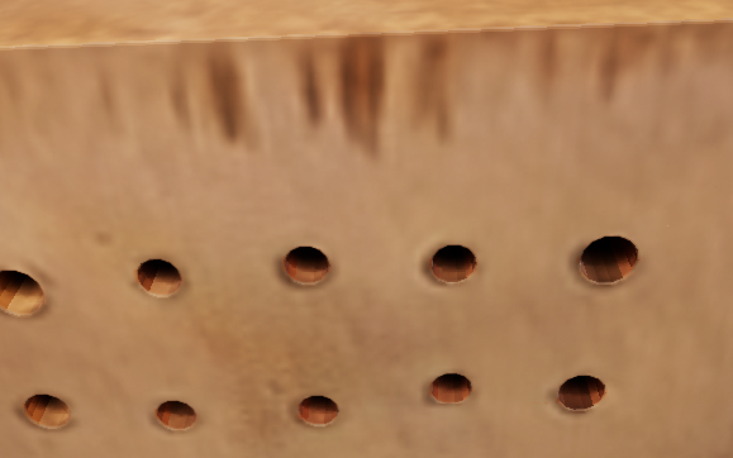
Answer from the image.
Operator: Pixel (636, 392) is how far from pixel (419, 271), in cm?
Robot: 2.3
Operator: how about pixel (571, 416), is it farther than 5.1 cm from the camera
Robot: Yes.
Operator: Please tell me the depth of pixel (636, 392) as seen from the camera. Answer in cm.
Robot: 7.2
